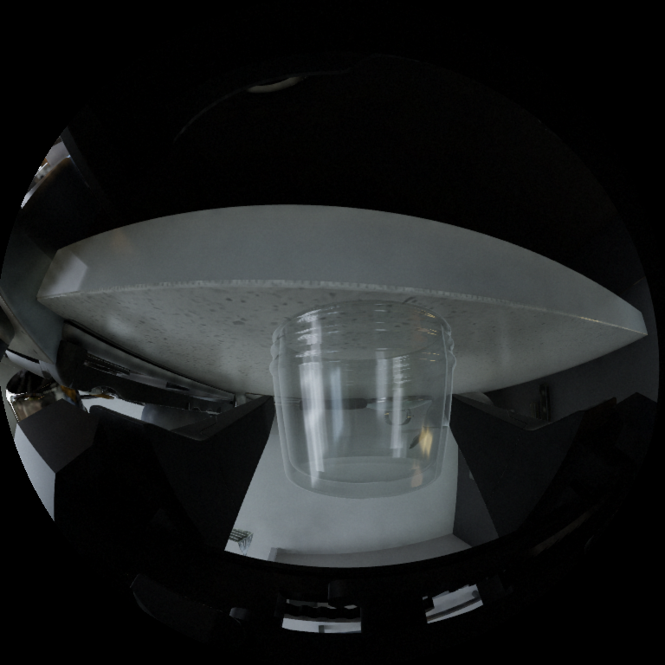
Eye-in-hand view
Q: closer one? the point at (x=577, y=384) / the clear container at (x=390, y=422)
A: The clear container at (x=390, y=422).
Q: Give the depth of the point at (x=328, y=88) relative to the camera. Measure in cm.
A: 11.0 centimeters.
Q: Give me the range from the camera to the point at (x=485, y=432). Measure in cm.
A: 6.9 centimeters.
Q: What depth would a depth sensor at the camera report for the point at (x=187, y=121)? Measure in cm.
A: 0.9 centimeters.
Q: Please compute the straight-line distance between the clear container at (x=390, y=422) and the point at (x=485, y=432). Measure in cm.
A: 4.4 centimeters.
